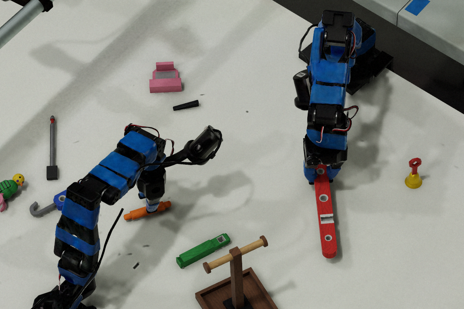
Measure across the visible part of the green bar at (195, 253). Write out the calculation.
True size ≈ 9.5 cm
Endpoints: (177, 263), (229, 236)
Apparent size = √((229 − 177)² + (263 − 236)²) = 59 px
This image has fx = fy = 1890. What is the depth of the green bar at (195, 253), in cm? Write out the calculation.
Depth = focal length × true size ÷ apparent size = 1890 × 9.5 ÷ 59 = 304.3 cm
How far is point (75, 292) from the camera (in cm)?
291.0
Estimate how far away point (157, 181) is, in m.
2.952
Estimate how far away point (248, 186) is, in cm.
309.1
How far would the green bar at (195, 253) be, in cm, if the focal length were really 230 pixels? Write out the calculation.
Depth = focal length × true size ÷ apparent size = 230 × 9.5 ÷ 59 = 37.0 cm
